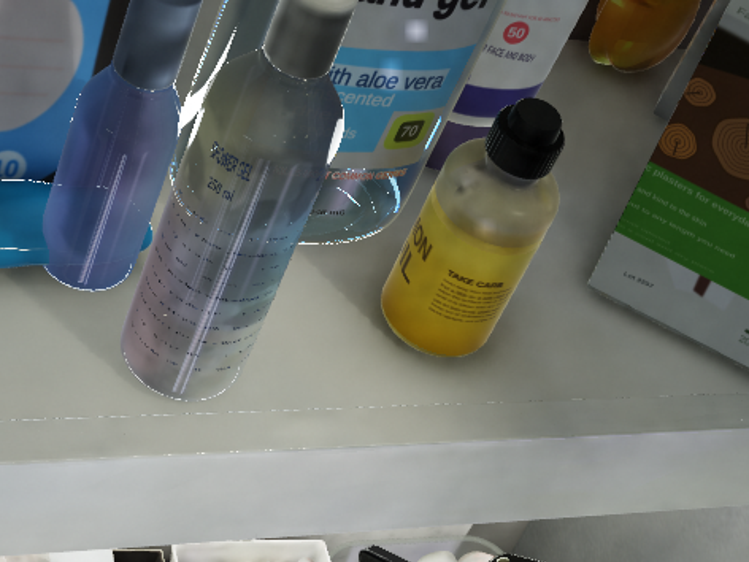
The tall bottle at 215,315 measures forty-six millimetres across.
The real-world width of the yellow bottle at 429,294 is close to forty-six millimetres.
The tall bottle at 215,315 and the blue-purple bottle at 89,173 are sixty-nine millimetres apart.
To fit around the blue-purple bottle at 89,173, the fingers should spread thirty-seven millimetres.
